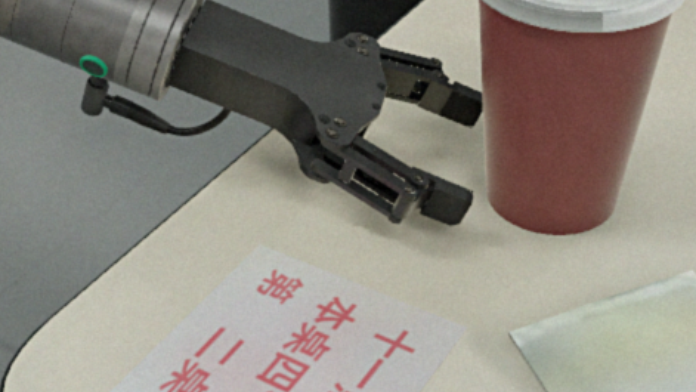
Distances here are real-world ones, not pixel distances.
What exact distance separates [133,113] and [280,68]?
0.087 m

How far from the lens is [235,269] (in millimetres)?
503

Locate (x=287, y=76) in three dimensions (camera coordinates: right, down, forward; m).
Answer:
(-0.028, -0.055, 0.508)

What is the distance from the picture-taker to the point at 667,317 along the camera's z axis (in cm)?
46.5

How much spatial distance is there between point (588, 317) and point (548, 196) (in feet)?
0.202

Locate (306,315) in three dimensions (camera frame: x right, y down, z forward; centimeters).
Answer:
(-1.8, 5.2, 47.9)

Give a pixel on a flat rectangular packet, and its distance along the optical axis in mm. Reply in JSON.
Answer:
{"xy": [667, 382], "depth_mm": 435}

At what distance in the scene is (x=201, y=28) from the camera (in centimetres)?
51.0

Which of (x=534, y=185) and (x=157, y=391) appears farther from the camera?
(x=534, y=185)

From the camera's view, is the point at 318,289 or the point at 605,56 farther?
the point at 318,289

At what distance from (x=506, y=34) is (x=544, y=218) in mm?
97

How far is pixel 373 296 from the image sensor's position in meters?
0.488

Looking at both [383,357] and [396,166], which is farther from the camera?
[396,166]

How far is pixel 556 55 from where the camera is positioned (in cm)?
44.7

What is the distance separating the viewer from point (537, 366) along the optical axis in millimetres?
450

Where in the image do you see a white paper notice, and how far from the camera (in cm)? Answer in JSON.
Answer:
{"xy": [302, 388], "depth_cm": 44.7}

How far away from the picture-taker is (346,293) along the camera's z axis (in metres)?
0.489

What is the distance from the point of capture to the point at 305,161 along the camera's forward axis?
50.4 cm

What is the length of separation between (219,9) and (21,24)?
0.092m
